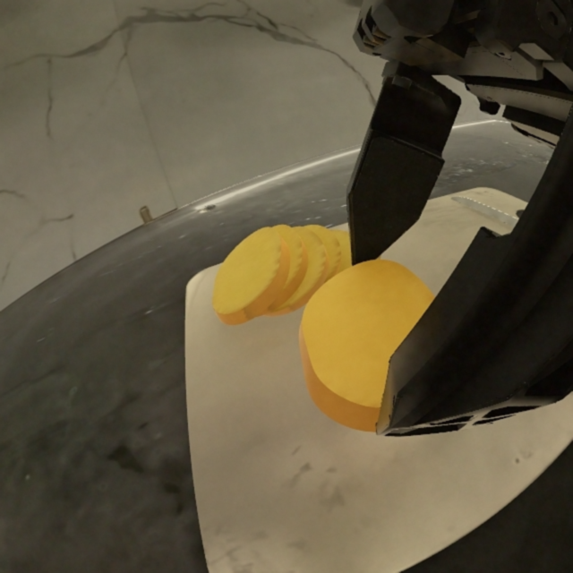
estimated 3D distance, pixel [520, 449] to the potato slice at [239, 291] (metres) = 0.14
sensor-to-pixel [354, 376] distance (metres) = 0.07
depth order pixel [209, 420] vs the potato slice at [239, 291] - farther = potato slice at [239, 291]
z offset pixel [427, 237] from pixel [388, 520] (metres) = 0.12
pixel [520, 449] depth (from camera) (metres) = 0.06
pixel [384, 357] depth (metres) = 0.07
pixel [468, 522] depth from viewpoint (metres) = 0.05
